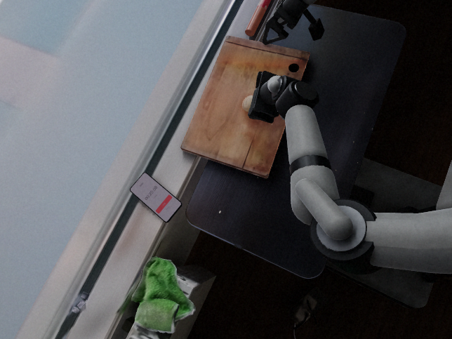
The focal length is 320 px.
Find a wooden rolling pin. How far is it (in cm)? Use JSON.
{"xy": [257, 19], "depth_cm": 101.1}
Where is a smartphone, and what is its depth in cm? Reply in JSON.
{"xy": [164, 208], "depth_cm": 90.6}
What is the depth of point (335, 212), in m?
0.410
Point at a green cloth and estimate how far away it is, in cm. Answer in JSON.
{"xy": [154, 302], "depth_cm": 81.1}
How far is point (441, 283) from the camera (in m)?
1.300
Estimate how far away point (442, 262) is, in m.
0.343
